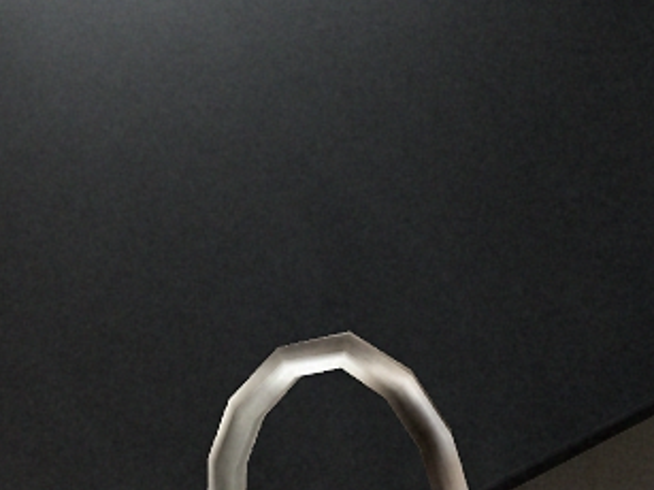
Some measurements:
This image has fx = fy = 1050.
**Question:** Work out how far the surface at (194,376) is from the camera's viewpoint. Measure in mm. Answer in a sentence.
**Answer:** The surface at (194,376) lies at roughly 210 mm from the camera.

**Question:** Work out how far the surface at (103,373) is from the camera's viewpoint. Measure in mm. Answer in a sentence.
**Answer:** The surface at (103,373) lies at roughly 210 mm from the camera.

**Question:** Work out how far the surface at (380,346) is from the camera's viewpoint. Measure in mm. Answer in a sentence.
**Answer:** The surface at (380,346) lies at roughly 213 mm from the camera.

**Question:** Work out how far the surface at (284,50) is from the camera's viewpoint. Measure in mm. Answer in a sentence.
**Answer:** The surface at (284,50) lies at roughly 260 mm from the camera.

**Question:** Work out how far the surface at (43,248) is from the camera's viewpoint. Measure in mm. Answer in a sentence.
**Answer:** The surface at (43,248) lies at roughly 228 mm from the camera.

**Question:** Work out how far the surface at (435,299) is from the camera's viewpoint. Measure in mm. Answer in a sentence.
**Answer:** The surface at (435,299) lies at roughly 219 mm from the camera.

